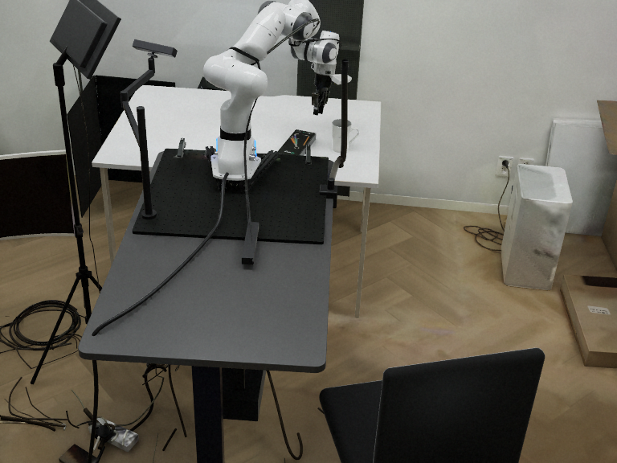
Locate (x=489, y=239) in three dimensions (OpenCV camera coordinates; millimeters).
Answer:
(961, 40, 4496)

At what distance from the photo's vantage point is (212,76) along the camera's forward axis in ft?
9.78

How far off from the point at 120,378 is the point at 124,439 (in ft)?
1.27

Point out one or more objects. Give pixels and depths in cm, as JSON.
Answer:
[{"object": "air cleaner", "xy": [545, 198], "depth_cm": 391.6}, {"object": "white flat panel", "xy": [596, 124], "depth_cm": 433.2}]

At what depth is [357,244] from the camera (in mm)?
4403

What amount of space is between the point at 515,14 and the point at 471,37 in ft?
0.75

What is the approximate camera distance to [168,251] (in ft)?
9.09

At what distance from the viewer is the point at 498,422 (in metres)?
2.29

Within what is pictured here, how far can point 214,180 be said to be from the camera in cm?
314.7

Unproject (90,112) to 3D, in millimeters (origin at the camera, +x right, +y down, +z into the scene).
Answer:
(-1155, -632, 4489)

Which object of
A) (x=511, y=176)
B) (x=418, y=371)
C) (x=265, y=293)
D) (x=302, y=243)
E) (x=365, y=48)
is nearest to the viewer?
(x=418, y=371)

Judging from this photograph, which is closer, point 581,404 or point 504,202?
point 581,404

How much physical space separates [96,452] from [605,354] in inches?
84.11

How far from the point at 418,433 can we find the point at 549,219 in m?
1.97

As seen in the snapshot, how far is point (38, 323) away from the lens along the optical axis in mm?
3776

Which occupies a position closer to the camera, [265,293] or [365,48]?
[265,293]

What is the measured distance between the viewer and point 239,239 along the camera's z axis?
2843 mm

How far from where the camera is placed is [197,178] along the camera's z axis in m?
3.16
